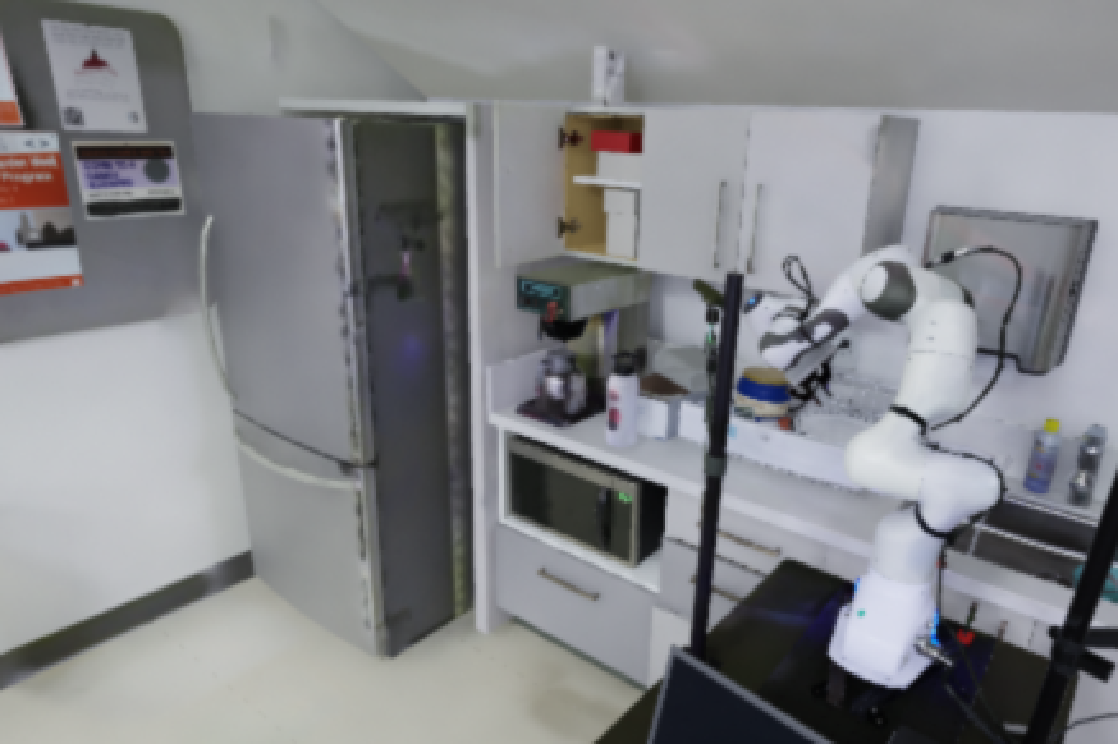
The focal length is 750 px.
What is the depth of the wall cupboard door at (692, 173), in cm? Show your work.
True size ≈ 45.4 cm
Edges: (683, 275), (698, 110)
Size in pixels = √((698 - 683)² + (275 - 110)²) = 166 px
Depth = focal length × true size / size in pixels = 750 × 45.4 / 166 = 205.1 cm
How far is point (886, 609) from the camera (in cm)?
129.2
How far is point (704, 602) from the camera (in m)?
1.285
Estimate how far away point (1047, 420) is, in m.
1.954
